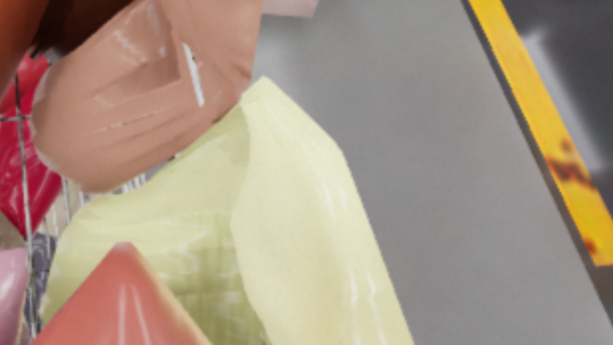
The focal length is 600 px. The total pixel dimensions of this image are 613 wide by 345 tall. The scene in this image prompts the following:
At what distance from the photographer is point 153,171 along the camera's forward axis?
131.5 cm

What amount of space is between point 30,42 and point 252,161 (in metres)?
0.211

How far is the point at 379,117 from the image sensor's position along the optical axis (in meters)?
1.543

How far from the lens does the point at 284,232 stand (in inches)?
6.48

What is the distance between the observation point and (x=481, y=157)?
5.132ft

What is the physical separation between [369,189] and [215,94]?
48.43 inches

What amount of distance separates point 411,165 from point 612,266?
484 mm

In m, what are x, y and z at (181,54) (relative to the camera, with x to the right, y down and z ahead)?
(-0.054, -0.051, 0.250)

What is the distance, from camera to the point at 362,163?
1.468 m

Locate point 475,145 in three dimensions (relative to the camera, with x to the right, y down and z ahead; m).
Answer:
(0.401, -0.070, 1.577)

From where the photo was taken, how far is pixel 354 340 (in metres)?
0.143

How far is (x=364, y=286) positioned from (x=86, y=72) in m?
0.206

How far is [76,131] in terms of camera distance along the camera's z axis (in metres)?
0.285

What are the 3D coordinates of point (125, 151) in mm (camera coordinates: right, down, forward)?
(-81, -9, 258)

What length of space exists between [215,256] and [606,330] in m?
1.416

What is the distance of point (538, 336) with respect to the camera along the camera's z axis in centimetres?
138.4

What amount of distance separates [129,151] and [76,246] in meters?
0.059

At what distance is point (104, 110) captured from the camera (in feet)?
0.902

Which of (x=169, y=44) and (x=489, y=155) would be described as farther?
(x=489, y=155)
